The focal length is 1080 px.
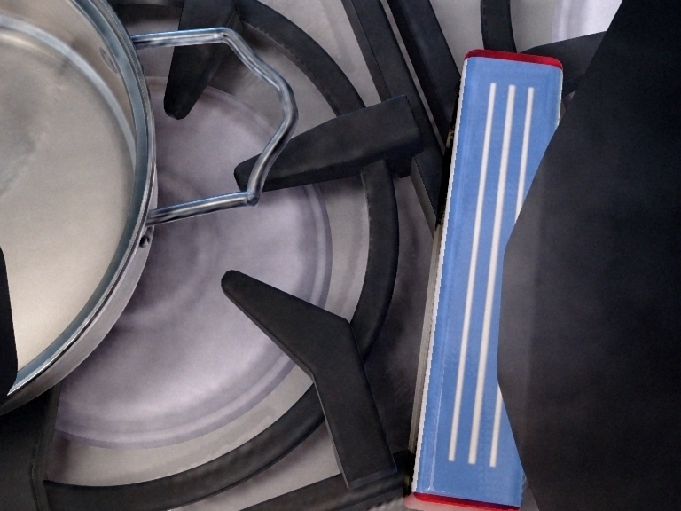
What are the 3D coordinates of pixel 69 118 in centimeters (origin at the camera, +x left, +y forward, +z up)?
(5.5, 21.8, 2.8)

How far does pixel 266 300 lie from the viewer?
0.684ft

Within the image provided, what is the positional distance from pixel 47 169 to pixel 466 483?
0.352ft

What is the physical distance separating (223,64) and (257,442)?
87 mm

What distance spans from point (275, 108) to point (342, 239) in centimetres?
3.4

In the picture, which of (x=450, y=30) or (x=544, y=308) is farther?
(x=450, y=30)

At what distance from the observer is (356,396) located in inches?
8.01

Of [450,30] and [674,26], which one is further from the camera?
[450,30]

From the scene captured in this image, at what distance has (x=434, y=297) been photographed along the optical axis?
171 mm

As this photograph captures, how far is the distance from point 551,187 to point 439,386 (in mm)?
100

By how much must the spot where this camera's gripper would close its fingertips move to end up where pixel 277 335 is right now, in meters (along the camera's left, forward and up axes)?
(0.005, 0.118, -0.011)

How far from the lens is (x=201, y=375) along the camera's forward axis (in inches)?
8.60

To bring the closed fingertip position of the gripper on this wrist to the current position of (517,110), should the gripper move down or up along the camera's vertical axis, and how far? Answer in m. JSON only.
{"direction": "up", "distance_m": 0.028}

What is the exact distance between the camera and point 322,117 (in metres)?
0.238

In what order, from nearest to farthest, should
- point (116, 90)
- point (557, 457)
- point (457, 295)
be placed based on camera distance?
point (557, 457), point (457, 295), point (116, 90)

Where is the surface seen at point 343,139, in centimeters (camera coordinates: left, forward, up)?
(-0.1, 21.6, 2.3)

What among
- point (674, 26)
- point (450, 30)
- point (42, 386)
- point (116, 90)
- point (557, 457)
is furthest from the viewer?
point (450, 30)

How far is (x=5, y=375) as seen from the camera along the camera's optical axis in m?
0.088

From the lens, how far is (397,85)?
229 millimetres

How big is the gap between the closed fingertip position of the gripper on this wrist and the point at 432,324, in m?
0.083

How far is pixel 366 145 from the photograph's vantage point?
21.6 centimetres

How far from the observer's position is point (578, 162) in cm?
6.2

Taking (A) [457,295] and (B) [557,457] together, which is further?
(A) [457,295]

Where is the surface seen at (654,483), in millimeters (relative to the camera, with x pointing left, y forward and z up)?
(-15, 51, -11)

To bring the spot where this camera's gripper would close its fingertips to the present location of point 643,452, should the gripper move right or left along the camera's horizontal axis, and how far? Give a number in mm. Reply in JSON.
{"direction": "right", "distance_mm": 22}

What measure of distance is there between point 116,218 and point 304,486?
0.210 feet
